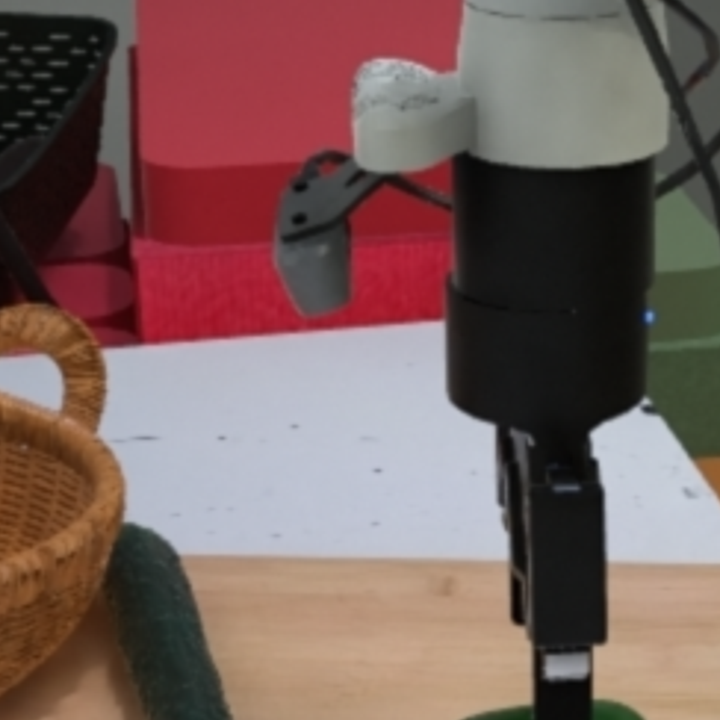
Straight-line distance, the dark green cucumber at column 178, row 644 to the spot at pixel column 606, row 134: 0.4 m.
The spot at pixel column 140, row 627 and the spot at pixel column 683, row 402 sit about 0.9 m from each other.
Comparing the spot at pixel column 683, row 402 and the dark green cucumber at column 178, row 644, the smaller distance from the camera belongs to the dark green cucumber at column 178, row 644.
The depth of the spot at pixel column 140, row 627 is 1.2 m.
